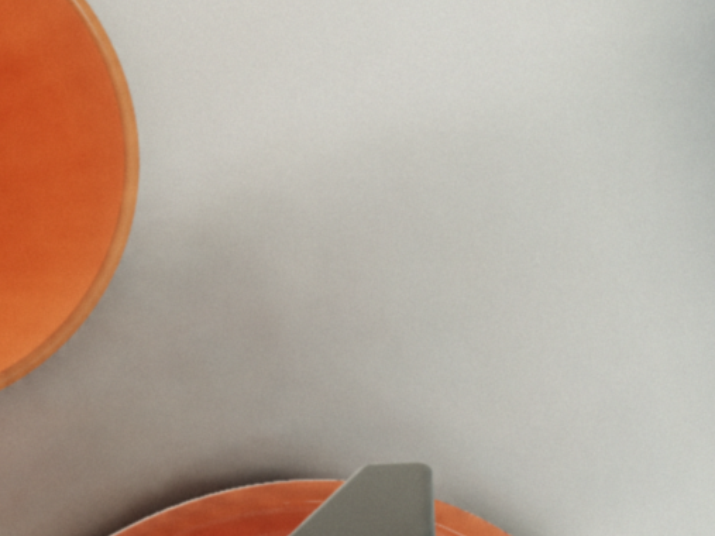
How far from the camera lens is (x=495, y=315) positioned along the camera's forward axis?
0.736ft

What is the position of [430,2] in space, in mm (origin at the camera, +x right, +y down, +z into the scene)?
(9, -32, 223)

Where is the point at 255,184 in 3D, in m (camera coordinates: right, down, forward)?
(-0.012, -0.010, 0.212)

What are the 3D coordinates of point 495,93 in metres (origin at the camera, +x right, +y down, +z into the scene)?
(0.017, -0.021, 0.226)

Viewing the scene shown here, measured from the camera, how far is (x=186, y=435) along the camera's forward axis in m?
0.207

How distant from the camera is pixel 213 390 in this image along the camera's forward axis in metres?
0.209

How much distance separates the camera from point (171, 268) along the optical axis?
8.16 inches

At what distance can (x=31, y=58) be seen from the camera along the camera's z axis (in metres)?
0.160

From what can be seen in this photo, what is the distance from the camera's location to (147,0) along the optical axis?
20.8cm

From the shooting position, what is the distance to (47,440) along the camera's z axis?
0.200 metres

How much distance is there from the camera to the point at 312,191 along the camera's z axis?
0.215 meters

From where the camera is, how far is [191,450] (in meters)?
0.207

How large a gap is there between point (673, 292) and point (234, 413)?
0.062 meters
